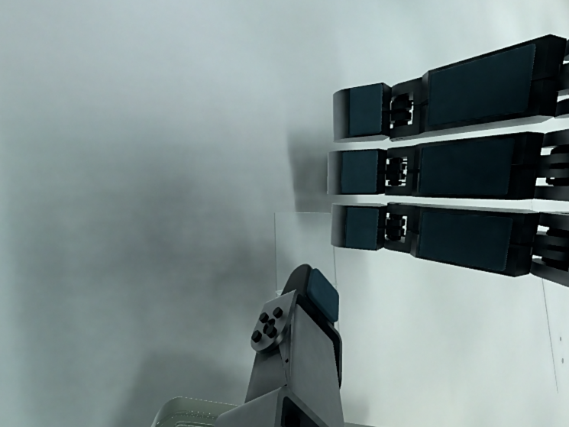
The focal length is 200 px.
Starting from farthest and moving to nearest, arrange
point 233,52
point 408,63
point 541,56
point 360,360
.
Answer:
point 408,63 > point 360,360 > point 233,52 > point 541,56

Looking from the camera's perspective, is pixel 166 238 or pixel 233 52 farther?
pixel 233 52

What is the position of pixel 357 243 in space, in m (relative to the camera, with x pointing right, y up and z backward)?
(0.039, -0.016, -0.111)

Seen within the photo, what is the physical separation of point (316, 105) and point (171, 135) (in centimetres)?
10.7

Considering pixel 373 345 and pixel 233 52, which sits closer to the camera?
pixel 233 52

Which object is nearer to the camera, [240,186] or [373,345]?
[240,186]

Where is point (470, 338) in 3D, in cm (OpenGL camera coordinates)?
(20.3, -13.7, -22.8)

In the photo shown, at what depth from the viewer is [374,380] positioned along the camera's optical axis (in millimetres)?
167

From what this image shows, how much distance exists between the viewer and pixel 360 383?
16.1cm

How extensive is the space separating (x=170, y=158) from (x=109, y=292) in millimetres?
74

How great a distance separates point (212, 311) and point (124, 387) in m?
0.05

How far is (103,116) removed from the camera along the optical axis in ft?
0.33

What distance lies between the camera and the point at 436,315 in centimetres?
20.5

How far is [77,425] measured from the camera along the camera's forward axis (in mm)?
92

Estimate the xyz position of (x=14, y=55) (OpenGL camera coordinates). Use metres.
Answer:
(-0.122, 0.071, -0.089)

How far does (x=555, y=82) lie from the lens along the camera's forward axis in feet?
0.25

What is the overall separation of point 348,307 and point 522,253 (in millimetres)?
106

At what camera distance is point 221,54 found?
12.9 centimetres

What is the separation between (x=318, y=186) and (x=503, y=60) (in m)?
0.10

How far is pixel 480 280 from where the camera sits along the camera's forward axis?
24.3 centimetres

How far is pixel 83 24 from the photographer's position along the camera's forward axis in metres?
0.10

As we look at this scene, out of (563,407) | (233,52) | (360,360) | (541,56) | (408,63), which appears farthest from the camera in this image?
(563,407)

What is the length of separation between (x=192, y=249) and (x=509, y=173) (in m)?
0.15
